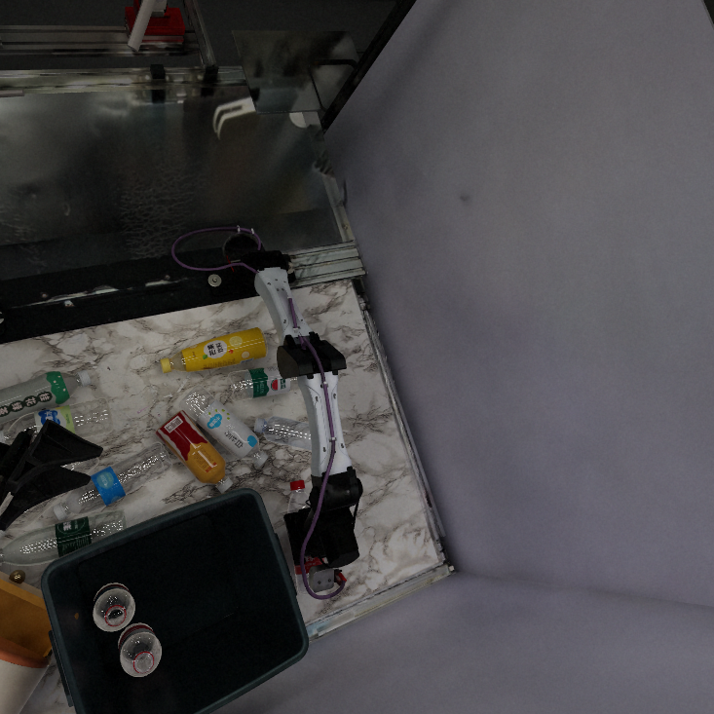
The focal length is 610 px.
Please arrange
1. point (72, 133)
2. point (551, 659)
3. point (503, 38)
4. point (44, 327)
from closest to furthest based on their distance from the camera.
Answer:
point (551, 659) → point (503, 38) → point (44, 327) → point (72, 133)

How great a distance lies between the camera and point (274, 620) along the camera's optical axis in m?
1.05

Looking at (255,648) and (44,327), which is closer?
(255,648)

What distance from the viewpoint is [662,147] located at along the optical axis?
0.81 meters

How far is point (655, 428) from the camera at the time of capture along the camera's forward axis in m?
0.91

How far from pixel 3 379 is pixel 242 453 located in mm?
471

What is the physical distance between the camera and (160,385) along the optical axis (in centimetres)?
128.2

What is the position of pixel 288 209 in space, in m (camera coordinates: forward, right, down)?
(1.490, -0.166, -0.360)

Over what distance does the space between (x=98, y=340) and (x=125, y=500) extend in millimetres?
325

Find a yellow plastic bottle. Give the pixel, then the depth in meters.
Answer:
(233, 348), 1.290 meters

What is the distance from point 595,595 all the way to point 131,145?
1315mm

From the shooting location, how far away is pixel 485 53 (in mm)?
1041

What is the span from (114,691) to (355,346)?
0.83m

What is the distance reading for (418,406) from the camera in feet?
4.81

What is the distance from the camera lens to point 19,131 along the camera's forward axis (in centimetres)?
128.9

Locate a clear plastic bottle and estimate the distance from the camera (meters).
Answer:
(115, 475), 1.153 meters

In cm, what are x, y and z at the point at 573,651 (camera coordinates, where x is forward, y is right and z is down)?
(88.5, 30.9, 41.9)

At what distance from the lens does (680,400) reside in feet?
2.83

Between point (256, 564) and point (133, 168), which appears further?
point (133, 168)
